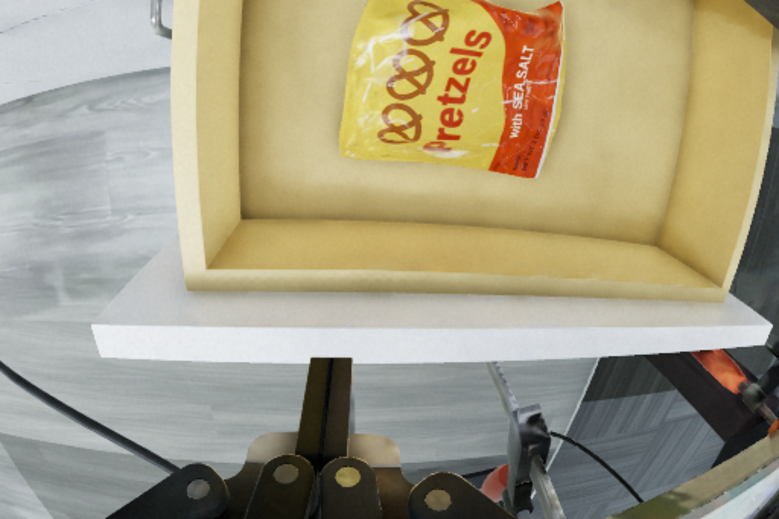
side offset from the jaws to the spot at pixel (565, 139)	right 15 centimeters
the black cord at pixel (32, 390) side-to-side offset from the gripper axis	left 21 centimeters
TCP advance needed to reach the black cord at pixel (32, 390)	4 centimeters
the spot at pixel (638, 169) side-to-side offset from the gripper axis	right 22 centimeters
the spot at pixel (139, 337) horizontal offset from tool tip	left 9 centimeters
